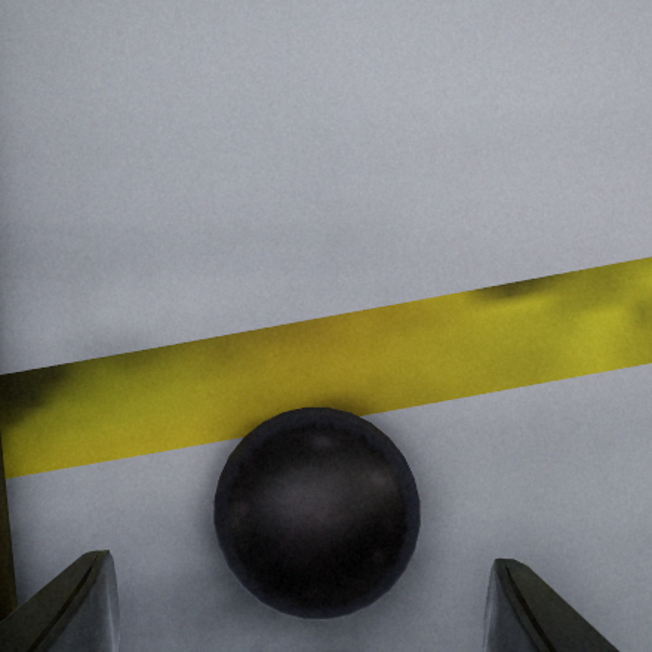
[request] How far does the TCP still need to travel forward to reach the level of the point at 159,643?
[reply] roughly 0.015 m
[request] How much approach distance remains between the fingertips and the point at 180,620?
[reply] roughly 0.016 m
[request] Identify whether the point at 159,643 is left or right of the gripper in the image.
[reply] left
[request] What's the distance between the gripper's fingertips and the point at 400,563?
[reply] roughly 0.024 m
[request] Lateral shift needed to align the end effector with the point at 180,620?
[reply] left by 0.019 m
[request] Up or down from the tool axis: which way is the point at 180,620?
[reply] down
